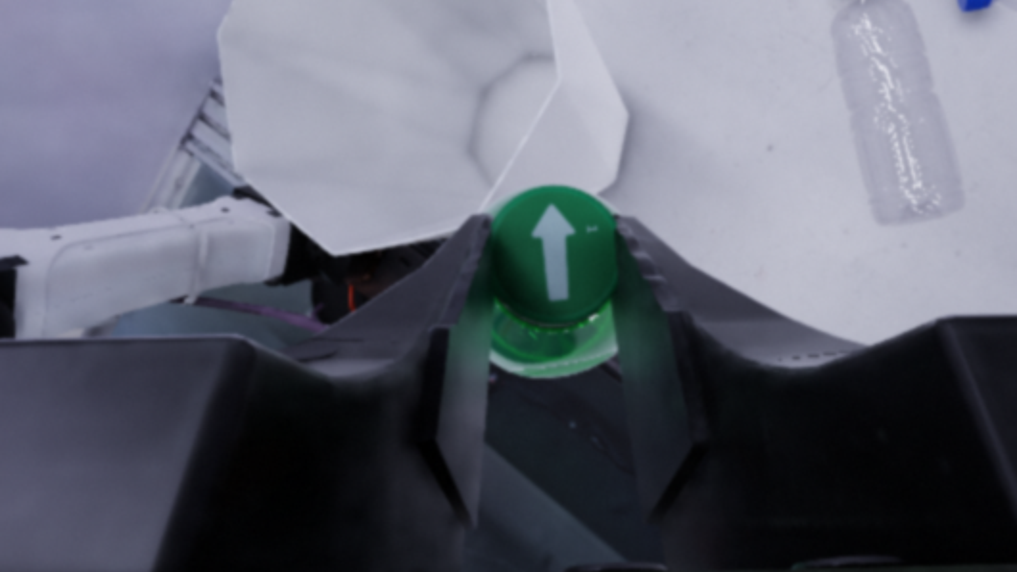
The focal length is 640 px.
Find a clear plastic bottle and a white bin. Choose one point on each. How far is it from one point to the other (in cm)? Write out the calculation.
Clear plastic bottle: pixel (898, 173), depth: about 47.1 cm
White bin: pixel (344, 54), depth: about 47.9 cm
Gap across the image: about 41.7 cm
Depth gap = 47.9 - 47.1 = 0.8 cm
Distance = sqrt(gap across the image^2 + depth gap^2) = sqrt(41.7^2 + 0.8^2) = 41.7 cm
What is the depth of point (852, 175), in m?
0.539
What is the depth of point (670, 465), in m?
0.092
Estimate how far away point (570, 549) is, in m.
0.601
